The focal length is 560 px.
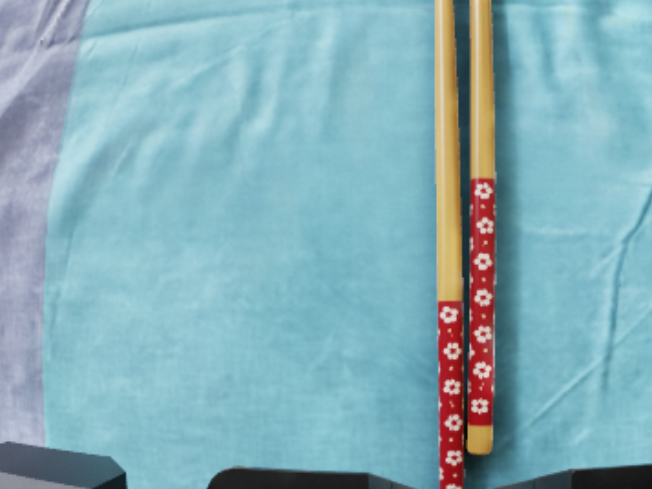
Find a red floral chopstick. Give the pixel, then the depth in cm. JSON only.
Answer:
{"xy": [448, 458], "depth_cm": 15.5}

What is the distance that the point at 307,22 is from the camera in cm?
19.1

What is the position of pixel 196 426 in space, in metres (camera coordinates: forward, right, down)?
(0.179, -0.045, 0.059)

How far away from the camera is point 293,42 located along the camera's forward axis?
191mm

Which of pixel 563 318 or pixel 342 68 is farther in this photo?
pixel 342 68

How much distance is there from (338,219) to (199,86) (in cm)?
7.2

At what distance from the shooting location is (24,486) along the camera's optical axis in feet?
0.24

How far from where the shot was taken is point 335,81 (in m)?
0.18

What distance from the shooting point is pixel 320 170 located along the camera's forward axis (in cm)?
18.3

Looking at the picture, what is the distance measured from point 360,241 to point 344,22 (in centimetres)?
7.9

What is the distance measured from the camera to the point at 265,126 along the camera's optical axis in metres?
0.19

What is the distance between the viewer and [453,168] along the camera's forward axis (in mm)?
167

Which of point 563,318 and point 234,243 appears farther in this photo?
point 234,243

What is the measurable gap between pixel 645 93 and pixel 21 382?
0.829 feet

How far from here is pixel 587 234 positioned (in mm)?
165

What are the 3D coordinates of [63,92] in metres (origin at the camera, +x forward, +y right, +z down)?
(0.207, -0.108, -0.062)

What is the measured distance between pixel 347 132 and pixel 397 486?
0.12 meters
